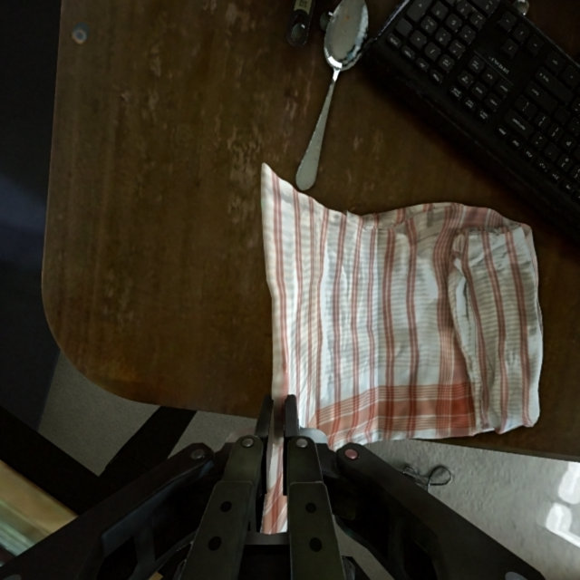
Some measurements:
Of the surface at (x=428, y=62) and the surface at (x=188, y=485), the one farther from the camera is the surface at (x=428, y=62).
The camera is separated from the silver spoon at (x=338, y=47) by 271 millimetres.
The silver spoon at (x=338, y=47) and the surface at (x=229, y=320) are 334 millimetres apart.
